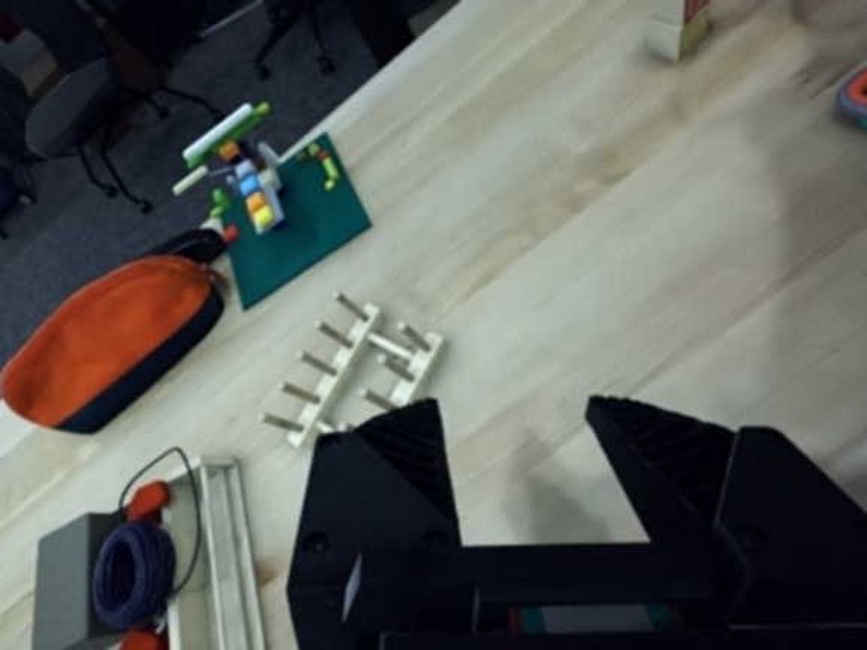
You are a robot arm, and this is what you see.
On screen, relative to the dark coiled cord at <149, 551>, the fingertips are higher.
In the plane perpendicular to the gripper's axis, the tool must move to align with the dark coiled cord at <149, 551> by 23.3cm to the left and 19.5cm down.
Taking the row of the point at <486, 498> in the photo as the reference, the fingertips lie above it.
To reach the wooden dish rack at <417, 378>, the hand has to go left.
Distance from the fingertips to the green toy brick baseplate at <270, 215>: 31.4cm.
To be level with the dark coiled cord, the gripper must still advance 7.4cm.
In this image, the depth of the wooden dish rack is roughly 36.9cm.
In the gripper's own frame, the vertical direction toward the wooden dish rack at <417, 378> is down.
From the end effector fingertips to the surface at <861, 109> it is 31.4cm.
